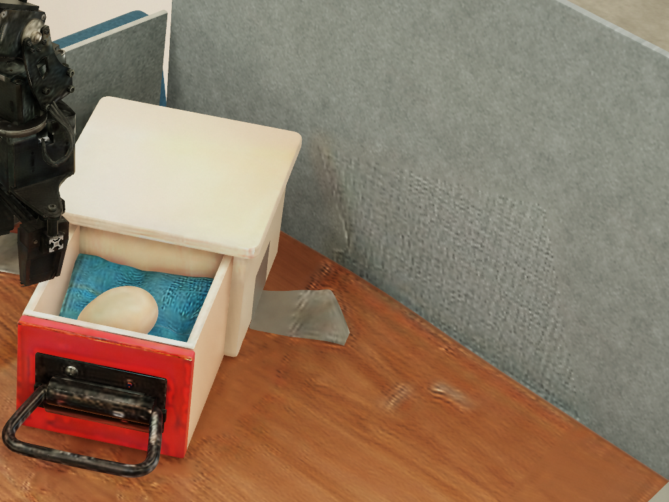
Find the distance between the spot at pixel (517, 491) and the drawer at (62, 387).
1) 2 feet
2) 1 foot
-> 2) 1 foot
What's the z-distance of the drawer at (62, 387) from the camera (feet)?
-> 4 feet
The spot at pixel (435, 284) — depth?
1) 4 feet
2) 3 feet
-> 1) 4 feet
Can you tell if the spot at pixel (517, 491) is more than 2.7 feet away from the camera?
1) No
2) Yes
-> 2) Yes
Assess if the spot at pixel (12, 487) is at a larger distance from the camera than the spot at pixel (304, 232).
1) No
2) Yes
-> 1) No
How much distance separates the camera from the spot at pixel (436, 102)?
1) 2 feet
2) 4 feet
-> 2) 4 feet
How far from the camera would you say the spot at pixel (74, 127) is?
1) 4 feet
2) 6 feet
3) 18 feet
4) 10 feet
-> 1) 4 feet
